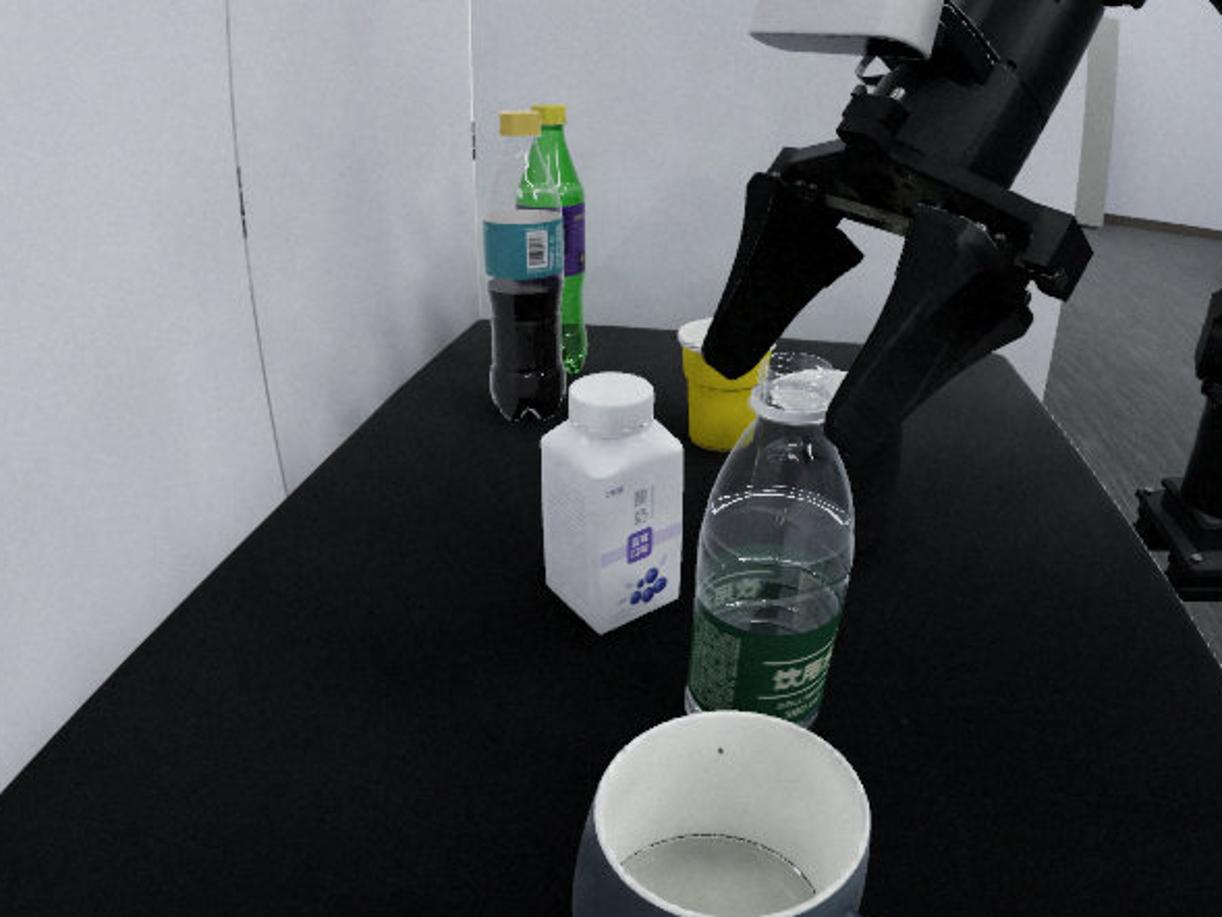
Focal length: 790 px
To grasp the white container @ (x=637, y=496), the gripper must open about 7.3 centimeters.
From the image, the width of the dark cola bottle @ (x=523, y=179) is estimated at 6.1 centimeters.
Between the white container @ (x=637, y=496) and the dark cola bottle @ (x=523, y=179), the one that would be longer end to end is the dark cola bottle.
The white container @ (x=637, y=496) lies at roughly 37.3 centimeters from the camera.
